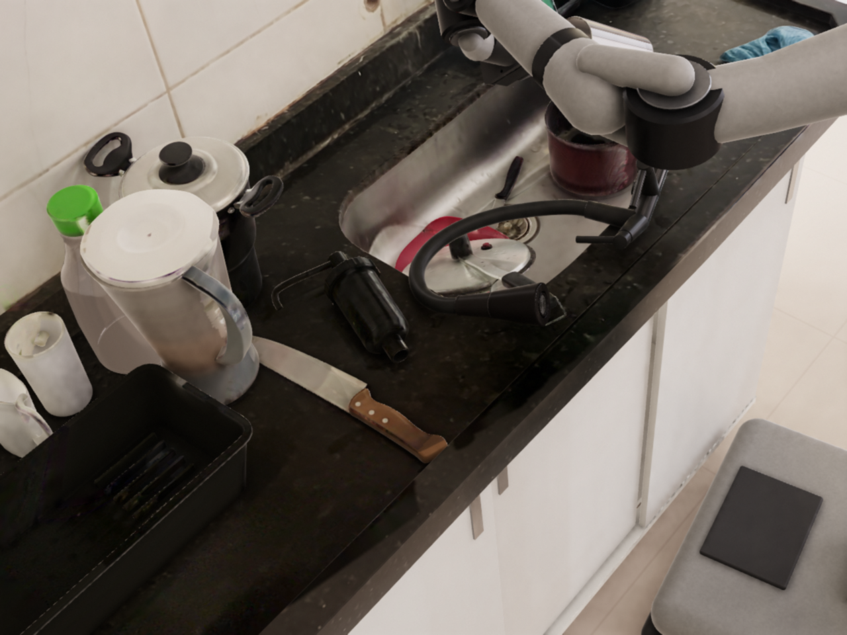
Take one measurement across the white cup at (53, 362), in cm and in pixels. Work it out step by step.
Actual size ≈ 6.2 cm
Opposite edges: (27, 380), (75, 348)
Size in the image = √((75 − 27)² + (380 − 348)²) = 58 px
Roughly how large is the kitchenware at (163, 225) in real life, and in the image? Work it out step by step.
Actual size ≈ 13.4 cm
Opposite edges: (99, 277), (199, 197)
Size in the image = √((199 − 99)² + (277 − 197)²) = 128 px
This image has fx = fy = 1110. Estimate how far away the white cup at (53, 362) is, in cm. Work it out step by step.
Depth = focal length × actual size ÷ size in the image = 1110 × 6.2 ÷ 58 = 118.7 cm
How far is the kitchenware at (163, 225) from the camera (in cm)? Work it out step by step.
Depth = focal length × actual size ÷ size in the image = 1110 × 13.4 ÷ 128 = 116.2 cm
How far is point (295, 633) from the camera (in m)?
1.068
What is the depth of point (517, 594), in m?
1.701
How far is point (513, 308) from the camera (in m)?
1.252
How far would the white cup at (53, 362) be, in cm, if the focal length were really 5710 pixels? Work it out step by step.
Depth = focal length × actual size ÷ size in the image = 5710 × 6.2 ÷ 58 = 610.4 cm
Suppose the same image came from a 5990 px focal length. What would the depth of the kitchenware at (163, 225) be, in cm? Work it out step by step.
Depth = focal length × actual size ÷ size in the image = 5990 × 13.4 ÷ 128 = 627.1 cm
